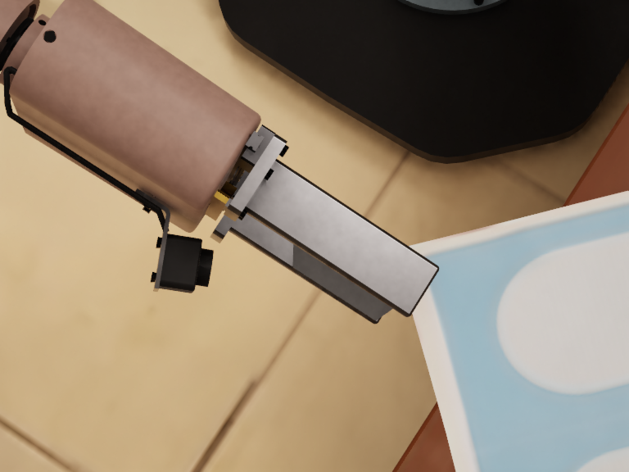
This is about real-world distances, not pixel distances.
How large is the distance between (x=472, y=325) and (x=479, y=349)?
0.01 metres

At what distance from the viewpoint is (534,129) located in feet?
4.98

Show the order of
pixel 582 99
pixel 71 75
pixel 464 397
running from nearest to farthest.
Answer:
pixel 71 75 → pixel 464 397 → pixel 582 99

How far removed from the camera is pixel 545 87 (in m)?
1.53

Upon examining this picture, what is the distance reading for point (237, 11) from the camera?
1.56 meters

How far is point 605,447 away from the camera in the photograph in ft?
2.46

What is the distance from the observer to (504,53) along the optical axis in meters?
1.54

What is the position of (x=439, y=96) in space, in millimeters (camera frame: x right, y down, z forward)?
(120, -135, 1530)

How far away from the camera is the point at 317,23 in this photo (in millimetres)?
1552

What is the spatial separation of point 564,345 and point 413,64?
80.9cm

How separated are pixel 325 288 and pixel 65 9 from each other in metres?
0.20

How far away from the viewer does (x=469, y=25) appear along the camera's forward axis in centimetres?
154.3

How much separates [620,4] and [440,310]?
0.85m

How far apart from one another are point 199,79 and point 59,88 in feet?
0.19

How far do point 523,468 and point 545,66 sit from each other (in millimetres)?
837

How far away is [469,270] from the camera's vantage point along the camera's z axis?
2.524 feet

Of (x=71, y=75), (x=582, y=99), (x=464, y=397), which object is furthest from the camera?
(x=582, y=99)

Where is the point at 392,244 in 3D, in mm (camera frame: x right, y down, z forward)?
(34, 4, 687)

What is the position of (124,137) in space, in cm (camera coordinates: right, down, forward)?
(-7.8, -4.1, 65.6)

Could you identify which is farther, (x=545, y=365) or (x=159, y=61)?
(x=545, y=365)

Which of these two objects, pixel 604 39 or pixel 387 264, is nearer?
pixel 387 264

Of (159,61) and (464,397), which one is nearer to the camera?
(159,61)

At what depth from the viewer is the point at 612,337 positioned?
75.9 centimetres
